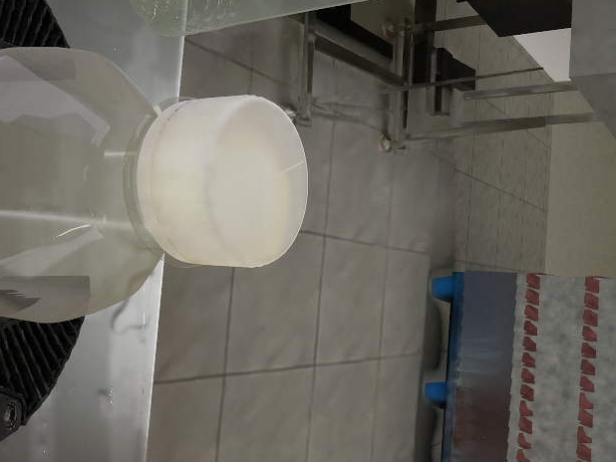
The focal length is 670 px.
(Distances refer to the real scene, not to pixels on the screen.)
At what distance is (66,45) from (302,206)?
0.307ft

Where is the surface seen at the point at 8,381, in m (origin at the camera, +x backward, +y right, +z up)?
(-0.146, -0.065, -0.033)

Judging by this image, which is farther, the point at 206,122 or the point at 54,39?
the point at 54,39

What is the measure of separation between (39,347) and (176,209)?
0.246ft

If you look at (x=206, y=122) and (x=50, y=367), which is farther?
(x=50, y=367)

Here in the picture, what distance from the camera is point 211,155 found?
0.10 m

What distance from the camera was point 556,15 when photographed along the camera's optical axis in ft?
5.38

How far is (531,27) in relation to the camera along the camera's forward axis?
172.5 centimetres

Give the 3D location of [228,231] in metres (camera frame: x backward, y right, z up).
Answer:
(-0.107, -0.013, 0.000)

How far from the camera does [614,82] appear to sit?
4.702 ft

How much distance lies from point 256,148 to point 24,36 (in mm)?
79

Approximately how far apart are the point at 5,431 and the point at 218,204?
8.0 centimetres

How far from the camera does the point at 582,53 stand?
141.3 centimetres

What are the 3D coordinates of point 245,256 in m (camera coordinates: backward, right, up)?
(-0.110, -0.010, -0.004)

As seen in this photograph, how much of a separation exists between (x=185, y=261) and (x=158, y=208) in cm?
1.4

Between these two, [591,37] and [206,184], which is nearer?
[206,184]

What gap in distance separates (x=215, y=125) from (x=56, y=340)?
91 mm

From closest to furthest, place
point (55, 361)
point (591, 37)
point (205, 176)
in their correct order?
point (205, 176), point (55, 361), point (591, 37)

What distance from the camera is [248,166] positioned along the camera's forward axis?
110 millimetres

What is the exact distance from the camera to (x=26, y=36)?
16.2 cm

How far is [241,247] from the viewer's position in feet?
0.36

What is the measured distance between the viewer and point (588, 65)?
4.605 feet

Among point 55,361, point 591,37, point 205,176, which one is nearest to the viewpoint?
point 205,176
